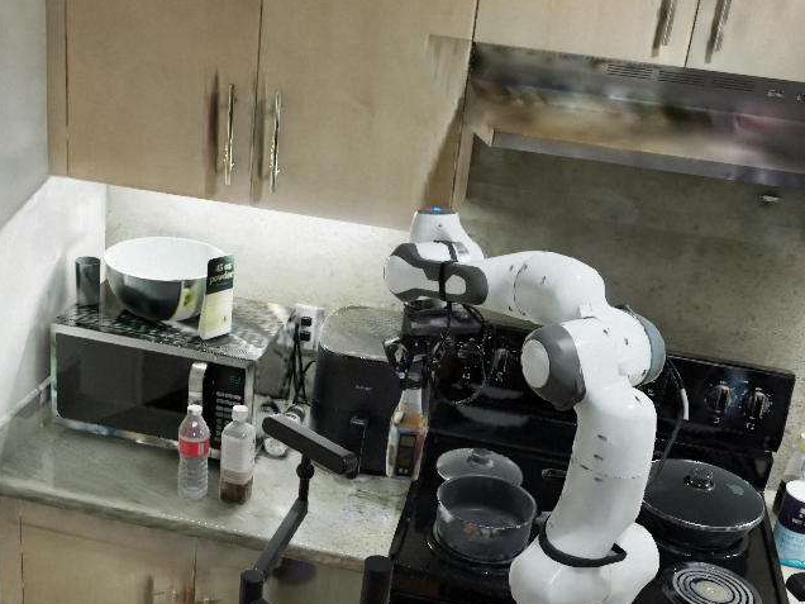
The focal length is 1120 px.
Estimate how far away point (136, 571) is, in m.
2.418
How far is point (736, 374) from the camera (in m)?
2.393
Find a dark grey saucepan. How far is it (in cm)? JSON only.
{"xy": [480, 504], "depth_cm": 229.0}
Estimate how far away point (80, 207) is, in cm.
258.5
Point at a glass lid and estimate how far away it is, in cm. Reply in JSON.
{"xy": [704, 494], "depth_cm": 227.0}
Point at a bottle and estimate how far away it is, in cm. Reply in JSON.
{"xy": [242, 480], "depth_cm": 232.6}
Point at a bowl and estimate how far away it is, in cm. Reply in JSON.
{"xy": [139, 271], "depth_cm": 263.1}
